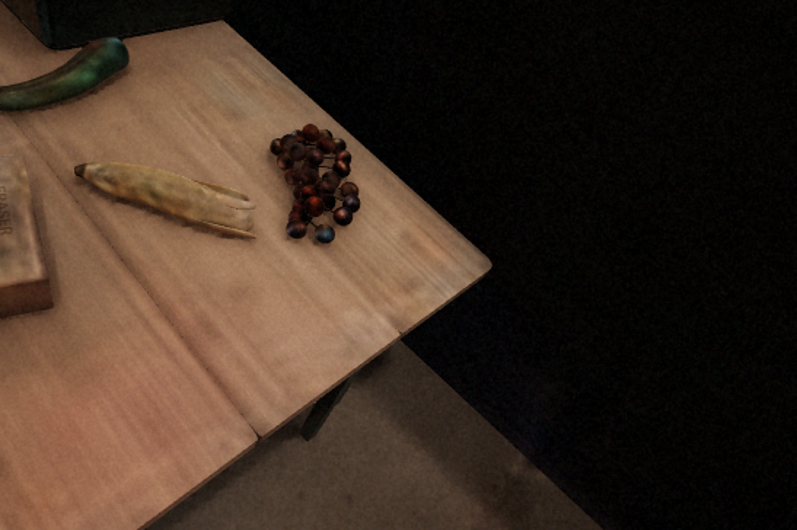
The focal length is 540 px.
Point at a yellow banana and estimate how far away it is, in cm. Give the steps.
Pixel: (121, 182)
Edge pixels: (74, 170), (253, 217)
Size in the image = sqrt((253 - 74)**2 + (217 - 170)**2) = 185 px
Physical size ~ 14.7 cm
Distance = focal length * physical size / size in the image = 540 * 14.7 / 185 = 42.9 cm
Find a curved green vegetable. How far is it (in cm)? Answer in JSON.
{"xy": [63, 82], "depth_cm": 48.4}
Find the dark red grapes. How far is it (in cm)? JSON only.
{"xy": [292, 146], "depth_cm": 49.8}
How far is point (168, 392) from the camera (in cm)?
35.6
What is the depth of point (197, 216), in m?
0.437
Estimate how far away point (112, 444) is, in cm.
32.6
